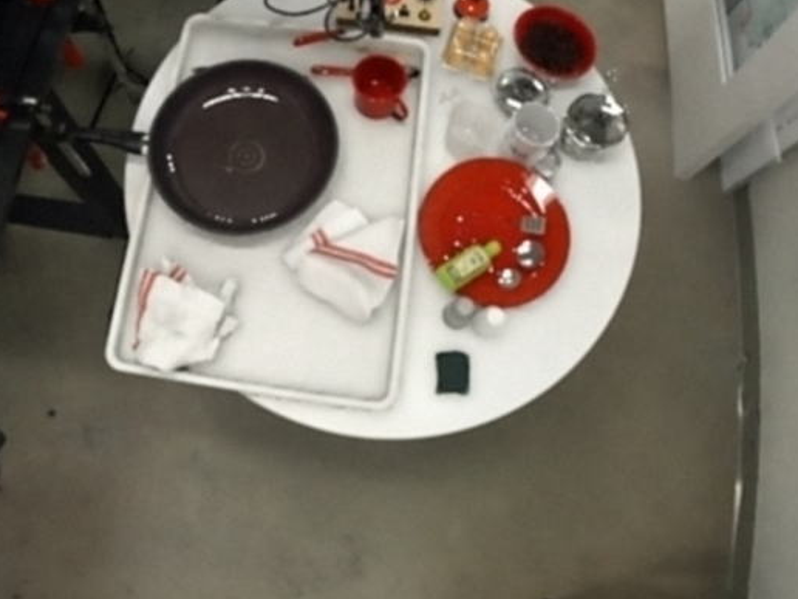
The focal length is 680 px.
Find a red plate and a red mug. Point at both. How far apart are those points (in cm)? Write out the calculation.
Red plate: at (514, 191), depth ≈ 112.6 cm
Red mug: at (368, 75), depth ≈ 115.5 cm
Difference across the image ≈ 31.7 cm
Depth difference = 115.5 - 112.6 = 2.9 cm
Straight-line distance = √(difference across the image² + depth difference²) = √(31.7² + 2.9²) = 31.8 cm
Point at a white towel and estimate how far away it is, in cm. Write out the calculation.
Position in the image: (364, 254)
Edge pixels: (309, 223), (392, 280)
Apparent span = √((392 - 309)² + (280 - 223)²) = 101 px
True span ≈ 16.3 cm
Distance = focal length × true span / apparent span = 680 × 16.3 / 101 = 109.7 cm
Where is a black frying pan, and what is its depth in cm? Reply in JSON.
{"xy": [226, 126], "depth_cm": 114.0}
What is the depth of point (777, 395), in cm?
158.1
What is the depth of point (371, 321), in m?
1.05
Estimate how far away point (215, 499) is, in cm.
163.6
